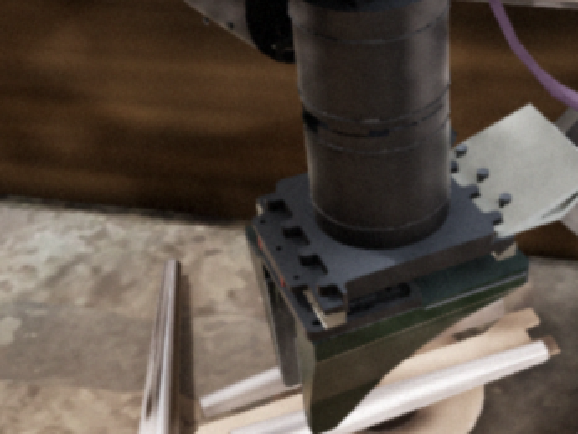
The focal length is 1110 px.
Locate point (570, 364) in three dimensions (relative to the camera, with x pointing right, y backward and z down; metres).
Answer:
(0.141, -0.543, 0.074)

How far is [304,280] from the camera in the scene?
1.434ft

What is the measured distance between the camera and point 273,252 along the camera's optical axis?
0.453 m

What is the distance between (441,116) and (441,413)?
0.165 m

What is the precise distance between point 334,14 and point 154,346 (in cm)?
25.1

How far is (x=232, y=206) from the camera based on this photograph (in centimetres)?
66.5

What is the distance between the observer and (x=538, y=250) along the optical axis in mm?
605

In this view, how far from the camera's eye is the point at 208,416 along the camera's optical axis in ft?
1.743

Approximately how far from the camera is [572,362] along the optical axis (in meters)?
0.544

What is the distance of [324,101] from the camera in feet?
1.329

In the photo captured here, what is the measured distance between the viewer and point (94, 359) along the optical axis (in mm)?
592

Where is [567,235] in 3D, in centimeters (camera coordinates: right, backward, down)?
(15.1, -59.3, 1.0)

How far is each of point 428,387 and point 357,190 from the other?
13.4 cm

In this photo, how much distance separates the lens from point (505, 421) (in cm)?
52.1

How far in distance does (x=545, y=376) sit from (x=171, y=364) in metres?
0.188

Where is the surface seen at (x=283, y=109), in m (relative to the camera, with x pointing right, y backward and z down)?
(-0.002, -0.609, -0.058)
